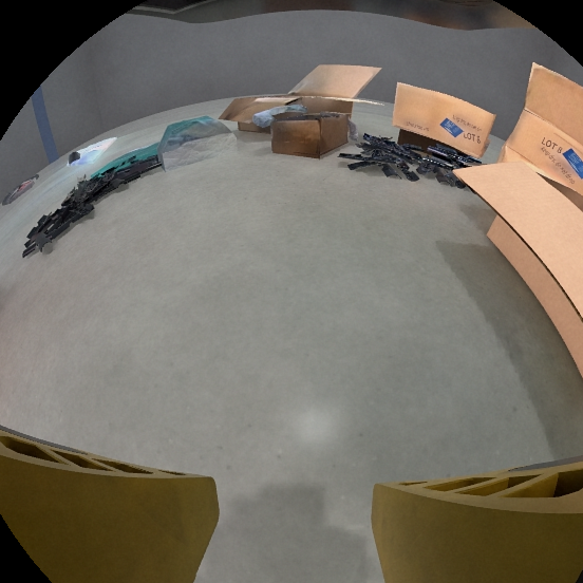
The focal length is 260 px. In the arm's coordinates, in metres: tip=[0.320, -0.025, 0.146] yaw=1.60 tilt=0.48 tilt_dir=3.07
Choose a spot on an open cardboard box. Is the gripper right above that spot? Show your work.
Open cardboard box: pixel (542, 239)
Going straight down, the gripper lands at: (299, 494)
Gap right in the image: about 0.214 m
Gap up in the image: about 0.170 m
Image right, in the arm's axes = (cos(yaw), sin(yaw)) = (cos(1.60), sin(1.60)) = (-0.029, 1.000)
Image up, in the arm's axes = (-sin(yaw), cos(yaw)) = (-1.000, -0.029)
Move = gap right * image right + gap up * image up = 0.214 * (-0.029, 1.000) + 0.170 * (-1.000, -0.029) = (-0.176, 0.209) m
New position = tip + move = (0.320, -0.025) + (-0.176, 0.209) = (0.144, 0.184) m
Distance to move = sqrt((-0.176)^2 + 0.209^2) = 0.273 m
Lined up (within 0.02 m)? 0.273 >= 0.02, so no
